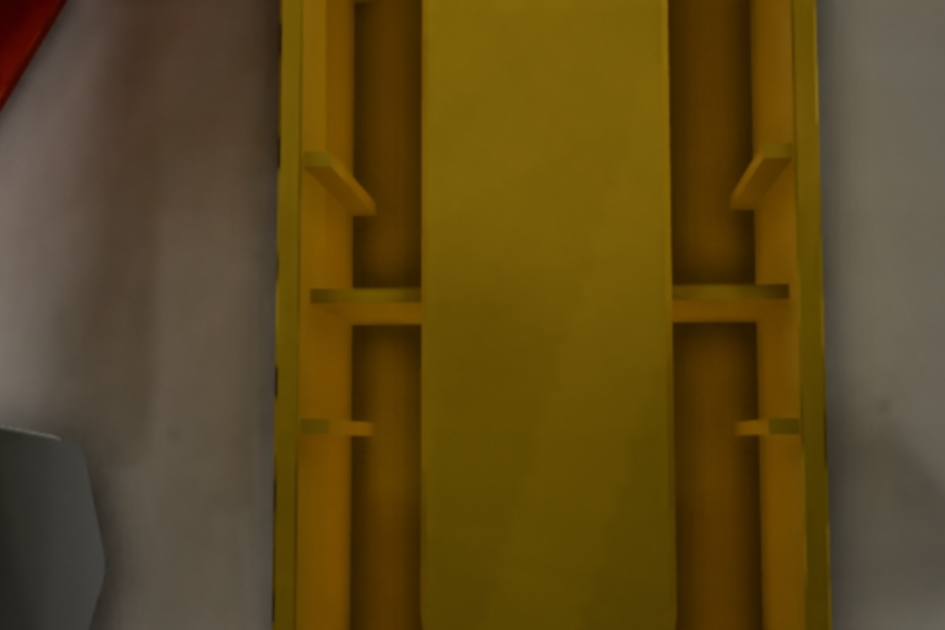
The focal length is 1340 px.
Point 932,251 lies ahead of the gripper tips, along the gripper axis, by 1.6 centimetres.
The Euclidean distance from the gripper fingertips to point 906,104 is 4.0 centimetres.
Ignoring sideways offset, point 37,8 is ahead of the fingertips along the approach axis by 3.2 centimetres.
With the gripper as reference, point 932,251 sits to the right.
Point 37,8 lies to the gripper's left.
